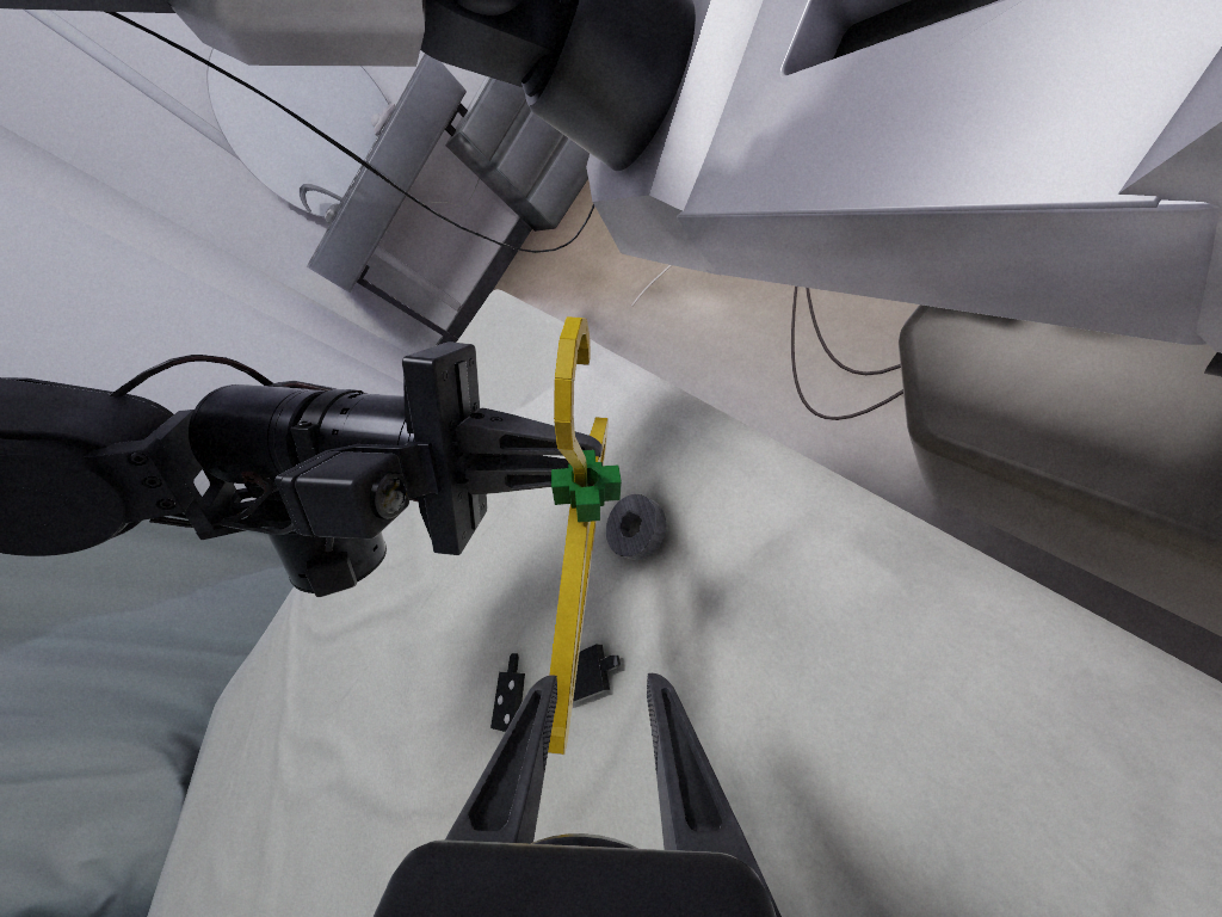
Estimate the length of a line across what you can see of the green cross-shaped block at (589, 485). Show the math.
Real size ≈ 3.0 cm
Opposite edges: (551, 489), (621, 483)
Size in pixels = √((621 - 551)² + (489 - 483)²) = 70 px
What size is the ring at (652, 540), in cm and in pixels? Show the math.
Real size ≈ 4.9 cm
Opposite edges: (621, 556), (650, 499)
Size in pixels = √((650 - 621)² + (556 - 499)²) = 64 px
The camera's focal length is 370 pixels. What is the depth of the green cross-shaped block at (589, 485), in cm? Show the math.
Distance from the camera = focal length · real size / size in pixels = 370 · 3.0 / 70 = 15.9 cm
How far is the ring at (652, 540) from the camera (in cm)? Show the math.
Distance from the camera = focal length · real size / size in pixels = 370 · 4.9 / 64 = 28.3 cm
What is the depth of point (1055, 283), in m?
0.105
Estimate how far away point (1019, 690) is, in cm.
15.0
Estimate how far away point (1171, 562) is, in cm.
24.0
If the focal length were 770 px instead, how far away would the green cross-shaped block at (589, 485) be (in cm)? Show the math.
Distance from the camera = focal length · real size / size in pixels = 770 · 3.0 / 70 = 33.0 cm
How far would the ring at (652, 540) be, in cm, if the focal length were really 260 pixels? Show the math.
Distance from the camera = focal length · real size / size in pixels = 260 · 4.9 / 64 = 19.9 cm
